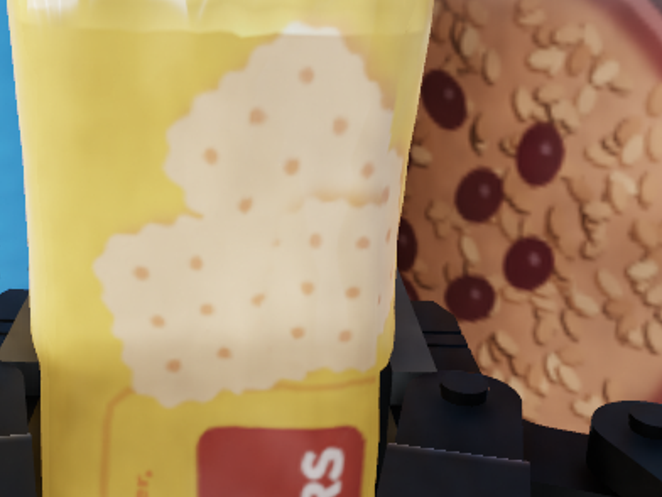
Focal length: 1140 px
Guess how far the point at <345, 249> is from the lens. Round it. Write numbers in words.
Five inches
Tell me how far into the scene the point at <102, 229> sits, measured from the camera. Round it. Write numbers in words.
Four inches
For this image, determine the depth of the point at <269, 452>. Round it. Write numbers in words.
Five inches
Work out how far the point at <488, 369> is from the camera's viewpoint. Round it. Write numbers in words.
Seven inches
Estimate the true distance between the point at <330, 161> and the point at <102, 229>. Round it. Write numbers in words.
One inch
